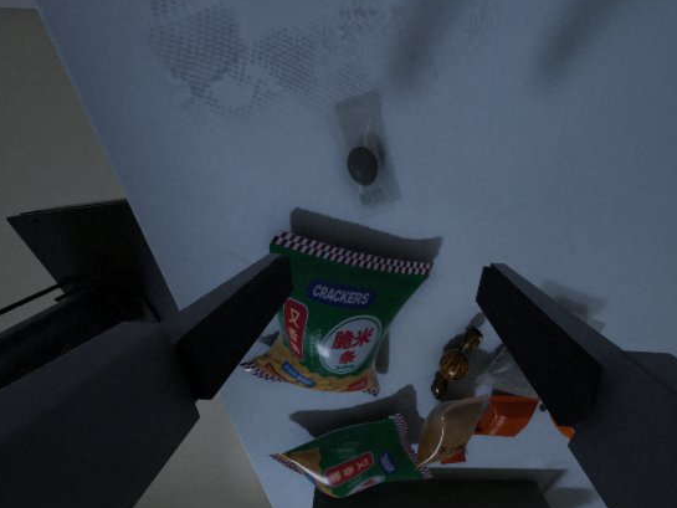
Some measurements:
the brown twist wrapped candy at pixel x=454, y=358 offset from gripper (L/R):
Right 5.8 centimetres
lateral and vertical TCP move to the green cracker bag at pixel x=328, y=299:
Left 3.2 centimetres and down 3.9 centimetres
L/R offset from the gripper to the small translucent candy packet at pixel x=369, y=175:
Left 0.9 centimetres
